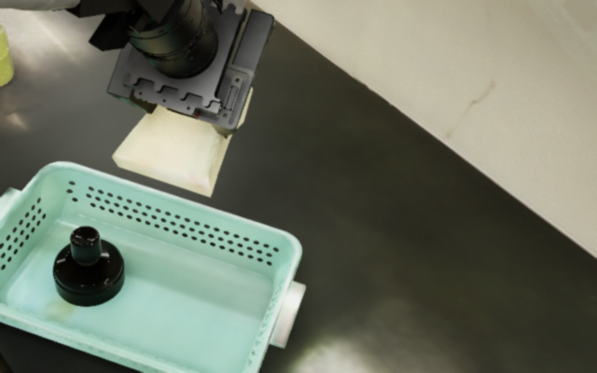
Input: Guess how far the black dispenser lid @ (x=97, y=275) is from the lens.
Output: Depth: 61 centimetres.
Input: Taking depth into account, what's the distance between pixel (x=56, y=366) and the mint-green plastic basket @ (x=216, y=308)?
Output: Around 15 centimetres, point to point.
Input: How far does the camera sit from the mint-green plastic basket @ (x=216, y=308)?
Output: It's 64 centimetres away.
Input: Camera distance of pixel (x=56, y=366)?
Output: Roughly 58 centimetres from the viewpoint.
Input: How much distance separates the camera from pixel (x=96, y=206)?
Output: That's 68 centimetres.
Input: In this photo, does pixel (x=108, y=112) lie less than 200 centimetres from the point the shot was taken from?
Output: yes
